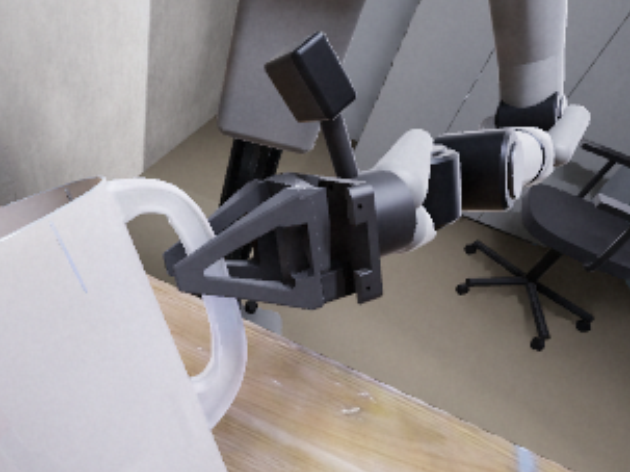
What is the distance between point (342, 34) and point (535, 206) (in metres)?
1.605

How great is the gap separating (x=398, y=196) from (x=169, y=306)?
1.076 ft

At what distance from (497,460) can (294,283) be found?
386 mm

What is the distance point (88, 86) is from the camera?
4.675ft

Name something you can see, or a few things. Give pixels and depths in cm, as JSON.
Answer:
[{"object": "pitcher", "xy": [46, 404], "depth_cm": 14.6}]

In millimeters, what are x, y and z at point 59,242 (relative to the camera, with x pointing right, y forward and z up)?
(-98, 150, -3)

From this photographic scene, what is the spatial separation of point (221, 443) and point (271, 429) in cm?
5.3

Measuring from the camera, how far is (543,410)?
5.822 ft

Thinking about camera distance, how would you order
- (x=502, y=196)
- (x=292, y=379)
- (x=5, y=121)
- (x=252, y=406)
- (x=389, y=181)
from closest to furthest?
1. (x=389, y=181)
2. (x=502, y=196)
3. (x=252, y=406)
4. (x=292, y=379)
5. (x=5, y=121)

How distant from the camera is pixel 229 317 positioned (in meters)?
0.251

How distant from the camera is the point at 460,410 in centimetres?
163.5

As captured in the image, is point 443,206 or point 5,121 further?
point 5,121

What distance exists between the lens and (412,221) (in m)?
0.271

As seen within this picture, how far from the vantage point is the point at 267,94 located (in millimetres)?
659

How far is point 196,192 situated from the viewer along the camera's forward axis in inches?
82.17

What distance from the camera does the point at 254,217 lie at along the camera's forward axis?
22.0cm

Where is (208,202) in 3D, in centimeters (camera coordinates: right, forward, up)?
(-54.3, 205.7, 15.9)
